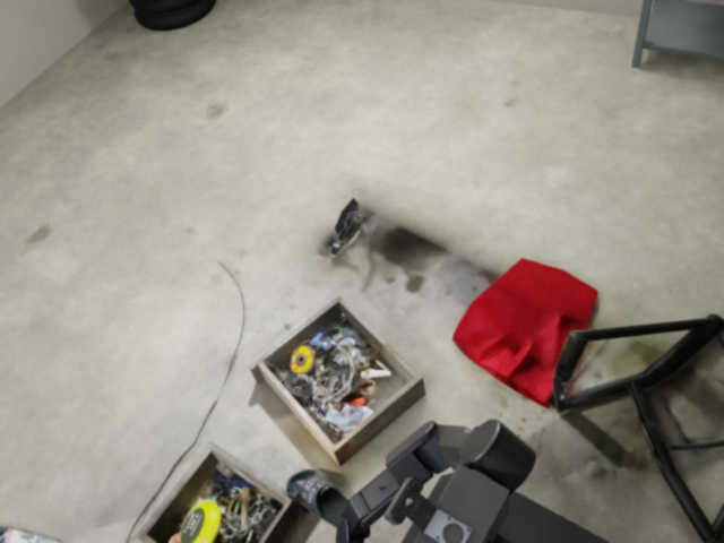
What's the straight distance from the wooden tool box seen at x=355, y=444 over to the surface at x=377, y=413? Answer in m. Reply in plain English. It's about 0.12 m.
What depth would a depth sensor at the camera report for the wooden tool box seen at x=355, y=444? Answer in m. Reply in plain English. The wooden tool box seen at x=355, y=444 sits about 2.13 m away.
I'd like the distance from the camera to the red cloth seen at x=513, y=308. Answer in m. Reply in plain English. That's 2.36 m.
